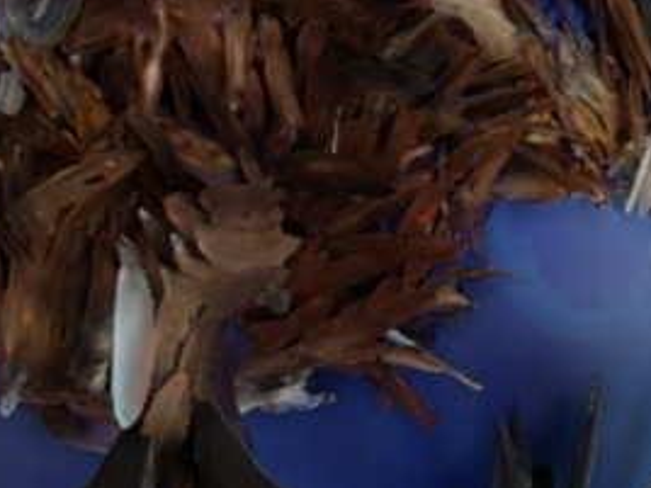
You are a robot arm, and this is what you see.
Point [450, 275] is it farther from camera than point [91, 103]? Answer yes or no.
=> yes
Point [40, 20] — depth, in inches? Reply in plain English.
=> I'd say 5.2 inches.
Quick check: how far is point [433, 54] from point [593, 74], in inches? Reply in plain English.
=> Estimated: 2.9 inches.
Is point [433, 54] less than 9.9 inches away from where the picture was taken? Answer yes or no.
=> yes
Estimate the camera's range to point [593, 74]. Answer in inches. Reply in plain English.
=> I'd estimate 8.6 inches.
What's the z-distance of point [205, 166] from the camera, in inches? Reply in plain English.
=> Somewhere near 5.7 inches.
